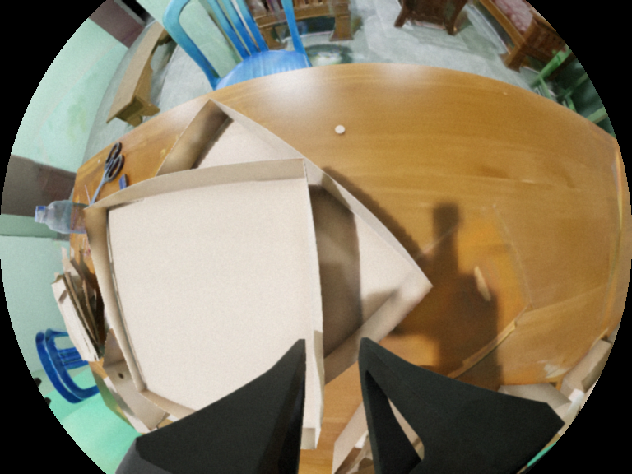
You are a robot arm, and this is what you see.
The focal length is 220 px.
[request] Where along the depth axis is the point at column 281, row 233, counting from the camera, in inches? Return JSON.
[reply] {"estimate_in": 3.8}
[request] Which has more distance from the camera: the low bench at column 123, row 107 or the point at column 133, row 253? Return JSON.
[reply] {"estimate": "low bench at column 123, row 107"}
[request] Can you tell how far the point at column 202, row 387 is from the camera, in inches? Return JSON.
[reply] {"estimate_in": 4.1}
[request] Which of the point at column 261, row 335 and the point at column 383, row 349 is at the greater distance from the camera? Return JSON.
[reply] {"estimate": "point at column 261, row 335"}
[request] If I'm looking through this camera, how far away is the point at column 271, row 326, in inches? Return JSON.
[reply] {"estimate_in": 3.9}
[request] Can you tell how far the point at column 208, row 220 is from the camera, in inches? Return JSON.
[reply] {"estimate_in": 3.8}
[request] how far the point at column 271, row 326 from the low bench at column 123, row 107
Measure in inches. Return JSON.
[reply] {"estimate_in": 77.0}
